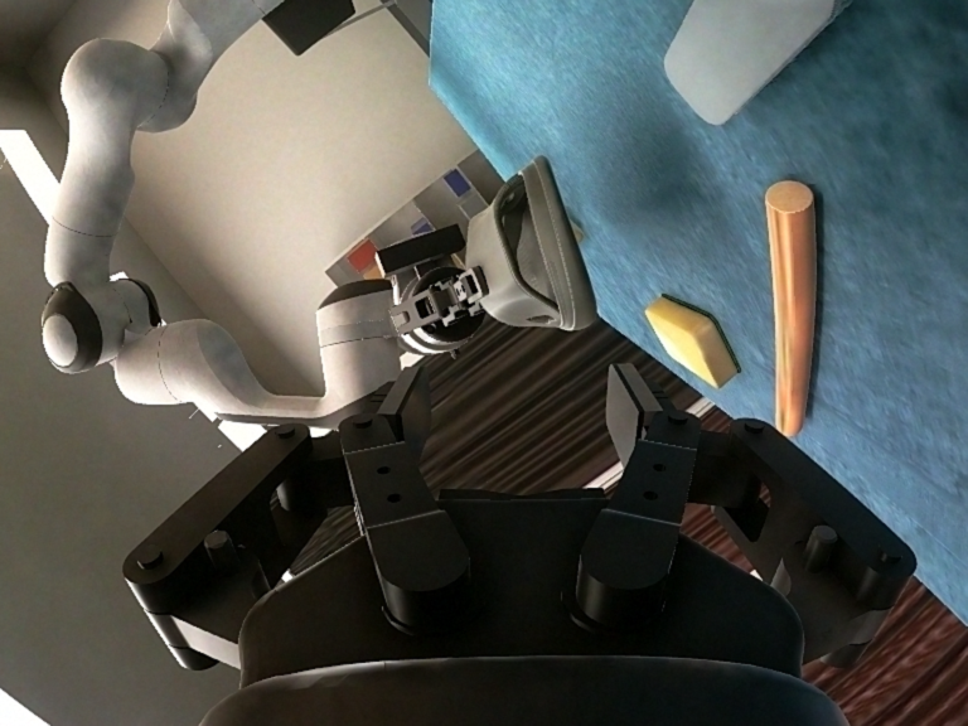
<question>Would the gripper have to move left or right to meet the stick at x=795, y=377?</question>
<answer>Right.</answer>
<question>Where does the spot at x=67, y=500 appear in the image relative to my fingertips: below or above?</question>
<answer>Below.</answer>
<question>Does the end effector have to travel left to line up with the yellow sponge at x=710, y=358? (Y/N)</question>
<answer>N.</answer>
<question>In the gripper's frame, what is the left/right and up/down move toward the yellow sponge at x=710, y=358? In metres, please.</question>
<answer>0.181 metres right, 0.075 metres down.</answer>
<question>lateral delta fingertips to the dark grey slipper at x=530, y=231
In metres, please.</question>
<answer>0.012 metres right.</answer>
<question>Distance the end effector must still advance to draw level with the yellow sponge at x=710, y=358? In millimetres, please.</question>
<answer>250 millimetres.</answer>
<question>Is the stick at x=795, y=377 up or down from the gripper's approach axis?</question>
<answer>Down.</answer>
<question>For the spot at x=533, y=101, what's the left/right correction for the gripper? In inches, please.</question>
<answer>0.7 inches right.</answer>
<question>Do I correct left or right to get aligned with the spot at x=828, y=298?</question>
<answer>Right.</answer>
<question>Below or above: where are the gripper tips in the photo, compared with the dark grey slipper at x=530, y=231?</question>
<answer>Below.</answer>
